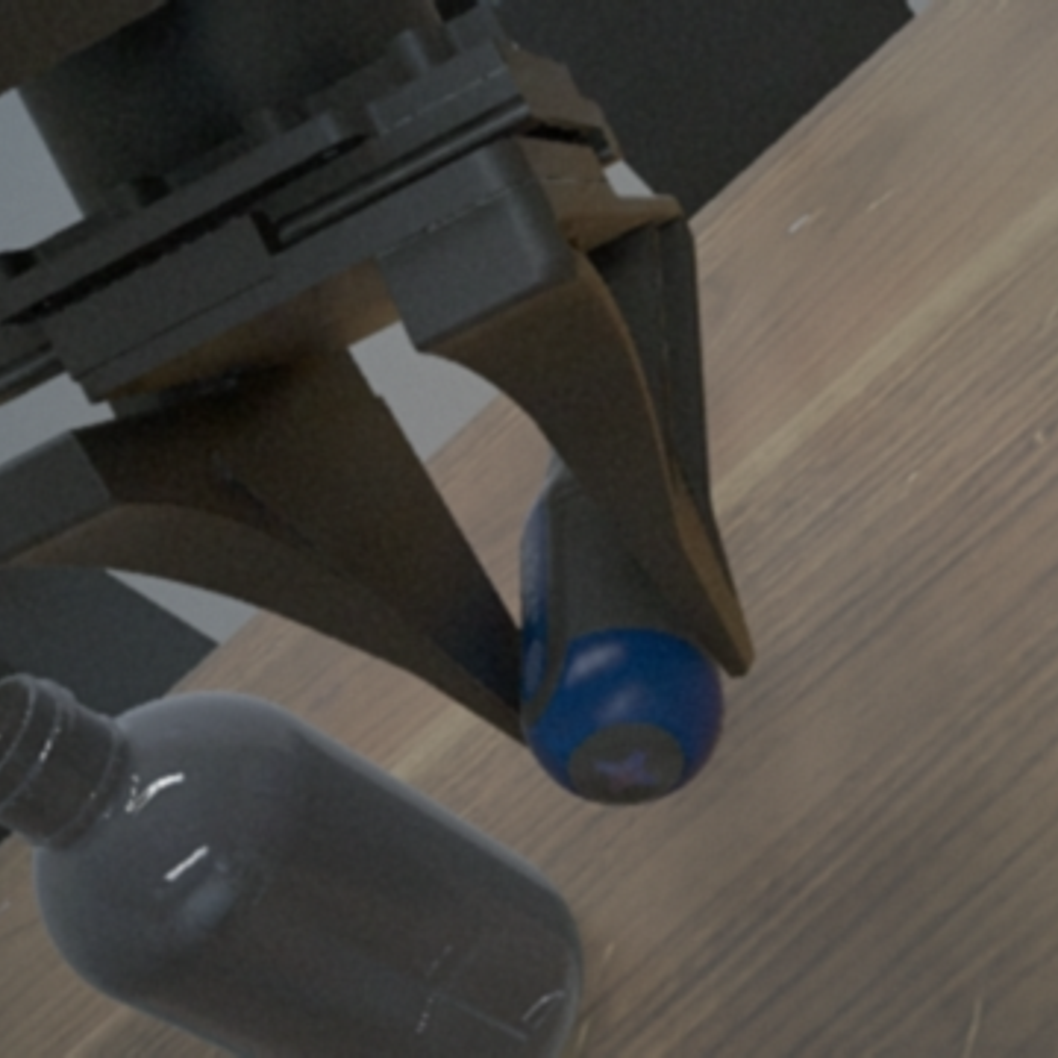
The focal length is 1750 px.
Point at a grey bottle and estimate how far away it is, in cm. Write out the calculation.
Location: (286, 839)
Endpoints: (175, 1028), (346, 746)
Size in the image = sqrt((346 - 175)^2 + (1028 - 746)^2) = 330 px
Real size: about 6.1 cm
Depth = focal length * real size / size in the image = 1750 * 6.1 / 330 = 32.3 cm
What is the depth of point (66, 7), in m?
0.162
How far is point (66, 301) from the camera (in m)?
0.211
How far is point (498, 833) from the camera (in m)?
0.434
